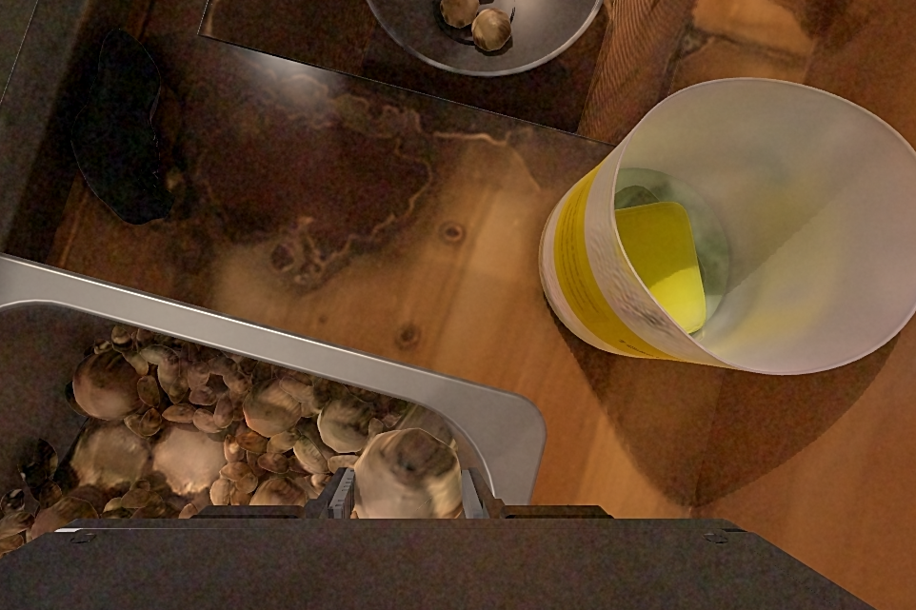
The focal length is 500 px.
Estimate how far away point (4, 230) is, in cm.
35.5
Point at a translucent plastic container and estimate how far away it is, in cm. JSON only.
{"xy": [825, 277], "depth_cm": 29.1}
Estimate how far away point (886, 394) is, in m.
0.259
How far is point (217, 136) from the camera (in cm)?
40.3
